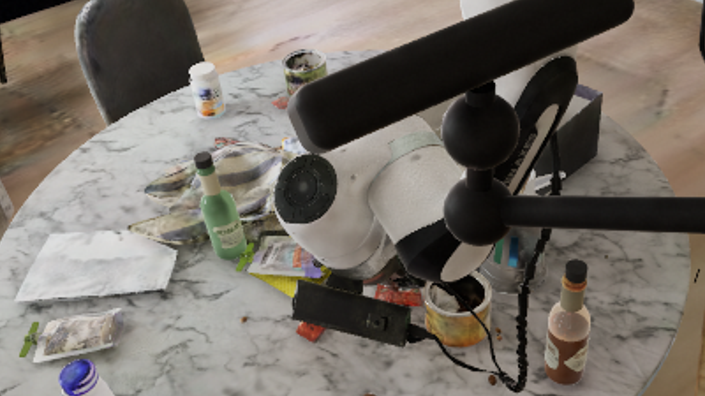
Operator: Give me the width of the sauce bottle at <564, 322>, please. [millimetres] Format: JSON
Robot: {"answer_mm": 44}
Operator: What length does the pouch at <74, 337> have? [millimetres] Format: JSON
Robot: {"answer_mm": 112}
